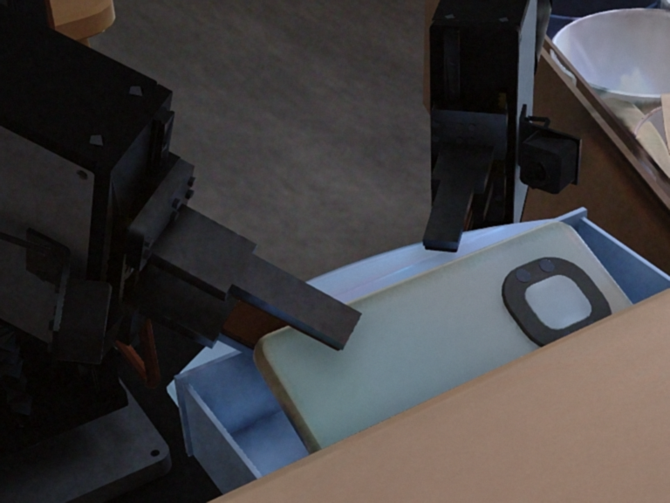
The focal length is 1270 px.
- Tell me the distance from the viewpoint to the point at (x=505, y=264). A rough figure will do.
- 54cm
- Determine the distance from the point at (x=505, y=264) to the point at (x=564, y=86). A rough figure will do.
- 53cm
- So how far away from us is the point at (x=359, y=397) in this picture? A rough figure will do.
- 48cm
- ok so the point at (x=564, y=86) and the point at (x=254, y=244), which one is further away from the camera in this shot
- The point at (x=564, y=86)
- Checking: how far is the point at (x=359, y=397) from the point at (x=463, y=10)? A rough figure will do.
- 24cm
- From this vantage point, how far off is the point at (x=258, y=466)? A rough figure will do.
- 51cm
- What's the depth to the point at (x=463, y=10)? A rough figure will do.
- 63cm
